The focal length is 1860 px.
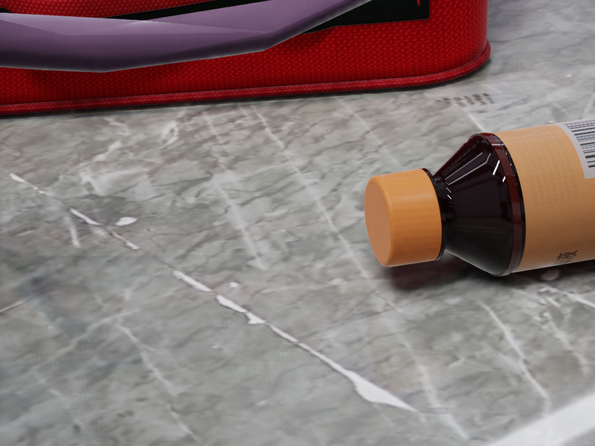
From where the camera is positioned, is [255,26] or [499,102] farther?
[499,102]

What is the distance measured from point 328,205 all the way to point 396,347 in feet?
0.333

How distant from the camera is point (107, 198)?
63.6cm

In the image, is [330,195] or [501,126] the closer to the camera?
[330,195]

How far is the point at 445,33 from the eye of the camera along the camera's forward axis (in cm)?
71.6

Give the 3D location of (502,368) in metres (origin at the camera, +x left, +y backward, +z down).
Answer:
(-0.058, -0.521, 0.041)

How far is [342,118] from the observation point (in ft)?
2.280

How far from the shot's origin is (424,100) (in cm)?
70.9

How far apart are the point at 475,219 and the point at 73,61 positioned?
321mm

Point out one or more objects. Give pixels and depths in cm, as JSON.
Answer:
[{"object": "brown medicine bottle", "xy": [529, 220], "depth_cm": 54.9}]

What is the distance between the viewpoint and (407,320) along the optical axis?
1.800 ft

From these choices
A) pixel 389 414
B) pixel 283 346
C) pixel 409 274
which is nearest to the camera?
pixel 389 414

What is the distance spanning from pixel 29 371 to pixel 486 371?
5.09 inches

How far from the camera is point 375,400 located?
507mm

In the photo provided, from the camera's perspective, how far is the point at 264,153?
26.27 inches

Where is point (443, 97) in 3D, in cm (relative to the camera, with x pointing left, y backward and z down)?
(-5.6, -71.0, -4.8)

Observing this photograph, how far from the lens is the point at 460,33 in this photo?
721mm
